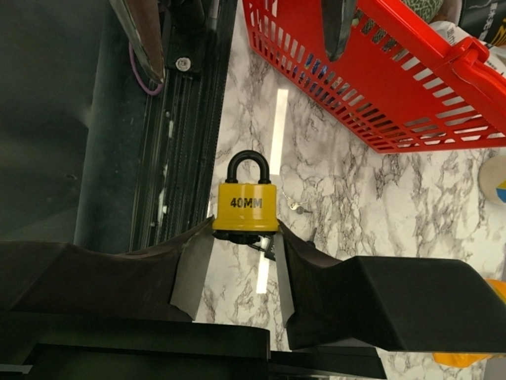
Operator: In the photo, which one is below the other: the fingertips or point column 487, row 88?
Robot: The fingertips.
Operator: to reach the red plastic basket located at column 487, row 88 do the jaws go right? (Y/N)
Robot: Y.
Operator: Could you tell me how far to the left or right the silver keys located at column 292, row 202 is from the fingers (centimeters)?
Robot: 8.5 cm to the right.
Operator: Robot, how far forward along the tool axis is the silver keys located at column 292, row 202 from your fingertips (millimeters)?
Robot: Around 173 mm.
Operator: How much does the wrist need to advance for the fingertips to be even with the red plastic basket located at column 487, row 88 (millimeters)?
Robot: Around 104 mm.
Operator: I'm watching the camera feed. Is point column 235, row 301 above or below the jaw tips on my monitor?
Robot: Below.
